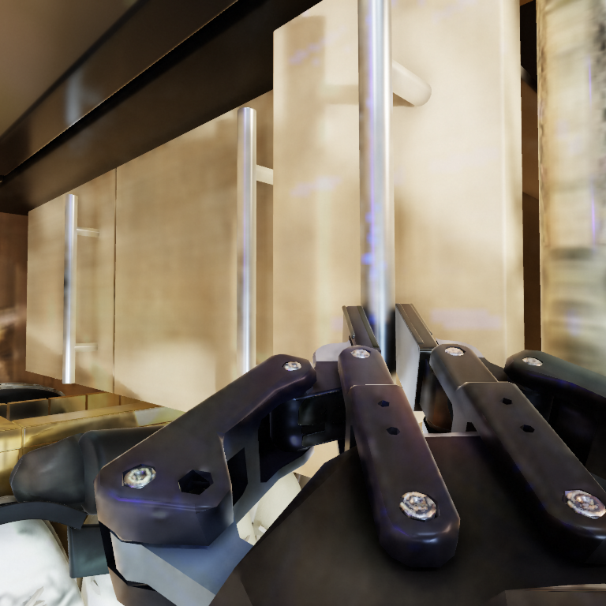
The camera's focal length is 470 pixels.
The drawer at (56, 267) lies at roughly 0.61 meters from the camera.
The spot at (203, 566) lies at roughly 0.07 meters from the camera.
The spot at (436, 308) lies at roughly 0.19 meters from the camera.
